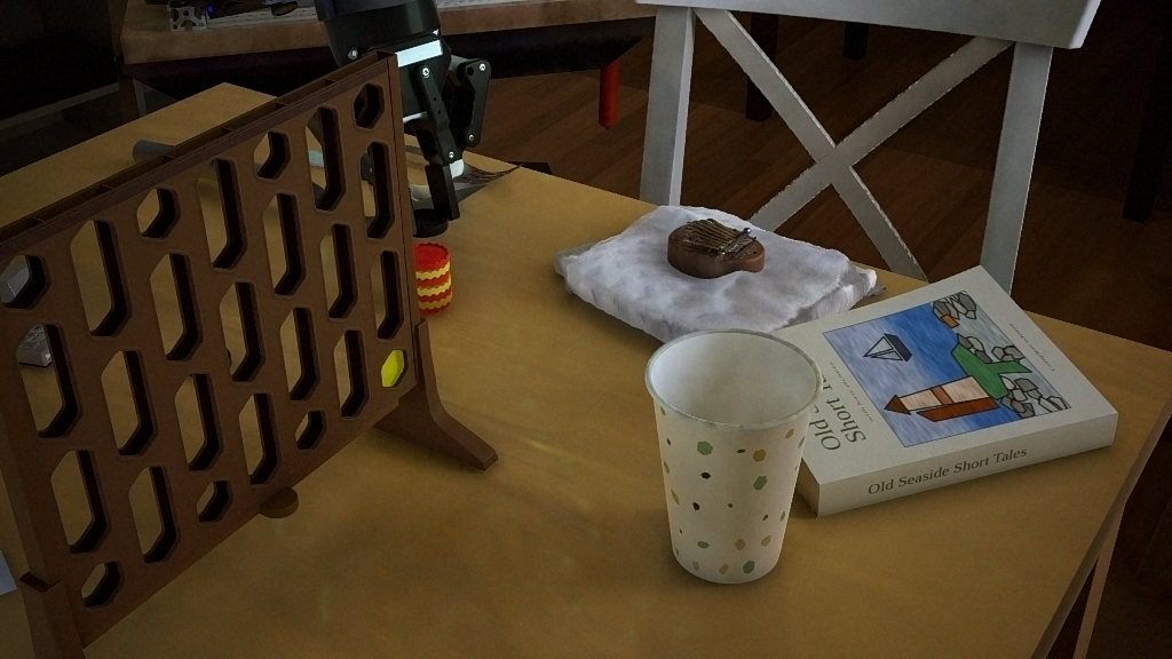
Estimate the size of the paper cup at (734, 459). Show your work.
Actual size: about 13.3 cm
Endpoints: (734, 328), (734, 583)
Size in pixels = 583 - 328 = 255 px
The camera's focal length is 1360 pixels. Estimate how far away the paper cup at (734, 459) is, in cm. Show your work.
Distance from the camera = focal length * actual size / size in pixels = 1360 * 13.3 / 255 = 70.9 cm
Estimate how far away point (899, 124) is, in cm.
126.1
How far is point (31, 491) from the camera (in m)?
0.562
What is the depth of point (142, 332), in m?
0.592
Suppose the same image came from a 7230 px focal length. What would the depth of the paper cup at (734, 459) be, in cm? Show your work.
Distance from the camera = focal length * actual size / size in pixels = 7230 * 13.3 / 255 = 377.1 cm
